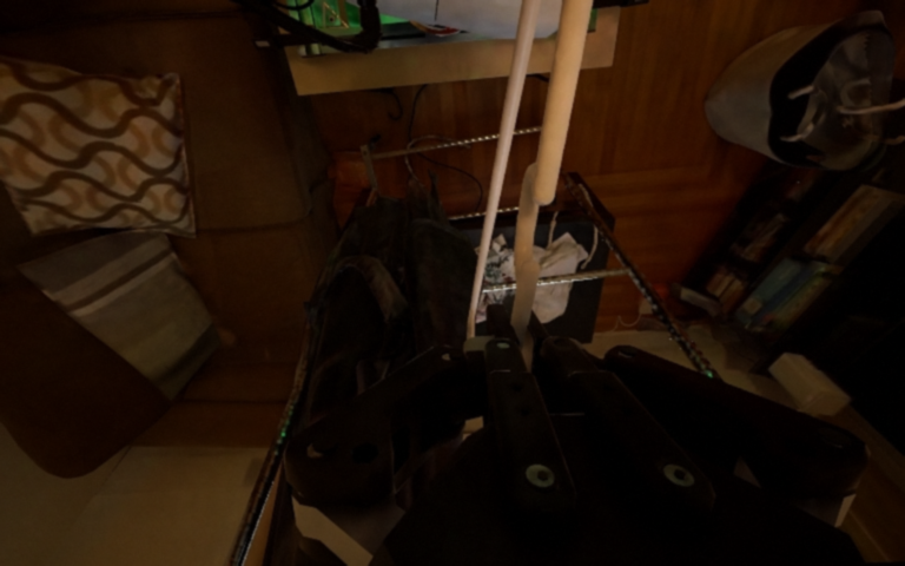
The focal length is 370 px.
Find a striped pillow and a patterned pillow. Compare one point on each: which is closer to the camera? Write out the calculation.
Striped pillow: pixel (145, 282), depth ~ 117.2 cm
Patterned pillow: pixel (63, 139), depth ~ 83.1 cm
Depths: 83.1 < 117.2
Closer to the camera: patterned pillow
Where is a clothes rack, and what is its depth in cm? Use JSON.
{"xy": [697, 361], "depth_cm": 60.2}
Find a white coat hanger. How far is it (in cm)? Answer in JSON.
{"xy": [537, 177], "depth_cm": 10.8}
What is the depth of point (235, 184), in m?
1.118
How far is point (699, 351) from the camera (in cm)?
61.2
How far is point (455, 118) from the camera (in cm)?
145.1
